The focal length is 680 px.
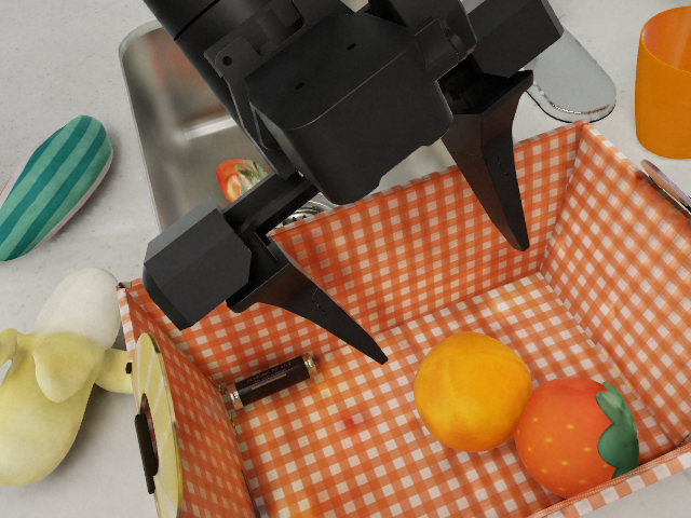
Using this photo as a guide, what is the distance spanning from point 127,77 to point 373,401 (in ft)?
1.483

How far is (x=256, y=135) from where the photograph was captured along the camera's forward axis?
23.7 cm

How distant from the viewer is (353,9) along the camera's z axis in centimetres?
73.7

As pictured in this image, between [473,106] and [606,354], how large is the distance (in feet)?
0.581

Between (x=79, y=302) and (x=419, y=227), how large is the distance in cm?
19.2

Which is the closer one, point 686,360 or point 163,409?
point 163,409

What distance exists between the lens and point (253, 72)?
0.231m

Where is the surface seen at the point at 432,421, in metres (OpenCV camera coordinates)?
(0.042, 0.079, 0.330)

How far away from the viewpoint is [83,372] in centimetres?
35.3

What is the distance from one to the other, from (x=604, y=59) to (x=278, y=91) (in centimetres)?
42.5

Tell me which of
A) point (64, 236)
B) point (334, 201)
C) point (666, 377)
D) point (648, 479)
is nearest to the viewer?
point (334, 201)

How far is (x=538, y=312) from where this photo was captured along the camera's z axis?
1.299 ft

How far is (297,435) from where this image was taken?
36.4 cm

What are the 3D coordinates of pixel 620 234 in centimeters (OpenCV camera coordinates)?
(14.2, -1.3, 35.0)

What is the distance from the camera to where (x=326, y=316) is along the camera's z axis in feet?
0.909

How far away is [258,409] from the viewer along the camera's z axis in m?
0.376

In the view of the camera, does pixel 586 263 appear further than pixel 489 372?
Yes
